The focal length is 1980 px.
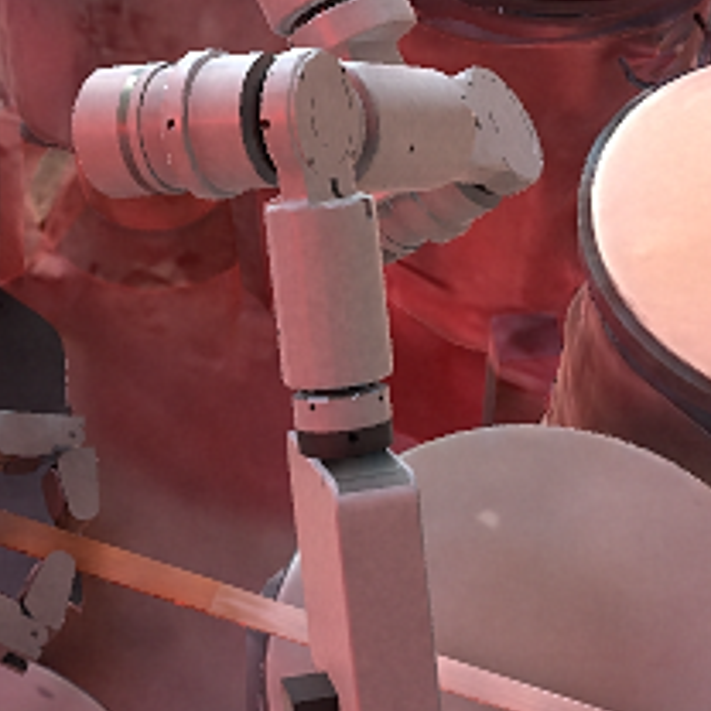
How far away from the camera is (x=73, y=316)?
251.6 centimetres

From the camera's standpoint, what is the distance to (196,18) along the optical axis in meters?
2.093

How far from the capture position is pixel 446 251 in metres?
2.089

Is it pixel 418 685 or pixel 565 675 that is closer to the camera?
pixel 418 685

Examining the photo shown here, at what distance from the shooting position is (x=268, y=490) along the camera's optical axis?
238.9 cm

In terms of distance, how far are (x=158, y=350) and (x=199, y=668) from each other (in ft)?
1.414

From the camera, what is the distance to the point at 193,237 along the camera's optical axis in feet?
8.367

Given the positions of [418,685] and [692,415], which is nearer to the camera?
[418,685]

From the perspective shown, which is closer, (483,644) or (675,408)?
(483,644)

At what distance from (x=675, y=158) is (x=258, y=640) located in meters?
0.539

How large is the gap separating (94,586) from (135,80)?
1.414m

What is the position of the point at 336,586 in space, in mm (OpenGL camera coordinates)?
(-8, -107, -929)

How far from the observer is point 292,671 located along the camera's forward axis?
1.378 metres

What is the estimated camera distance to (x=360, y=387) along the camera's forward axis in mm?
956

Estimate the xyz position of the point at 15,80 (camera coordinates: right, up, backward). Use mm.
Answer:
(-384, 312, -2257)

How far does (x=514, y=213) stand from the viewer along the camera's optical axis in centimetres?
199.9

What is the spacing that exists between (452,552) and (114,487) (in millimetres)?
1021
